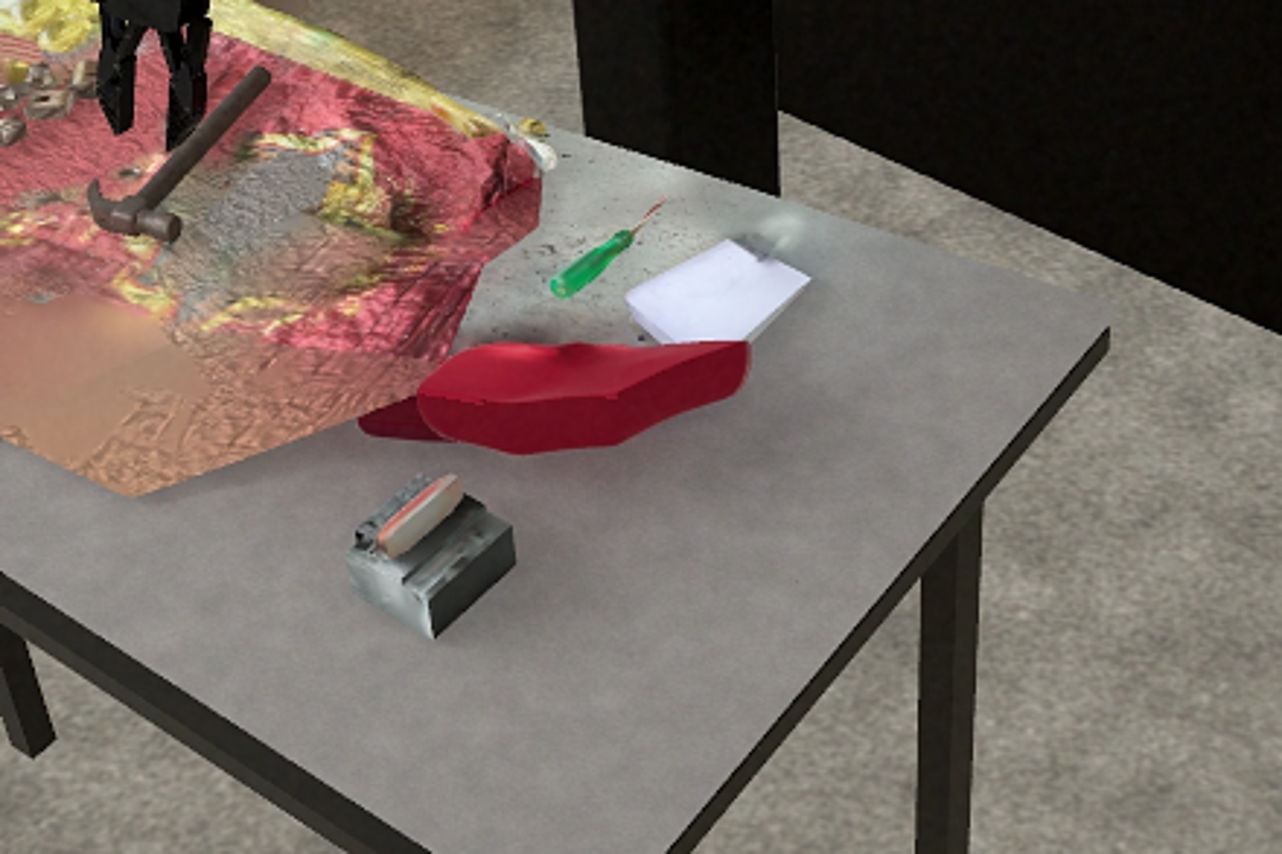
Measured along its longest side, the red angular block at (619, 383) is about 0.3 metres.
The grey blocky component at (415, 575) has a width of 0.1 metres.
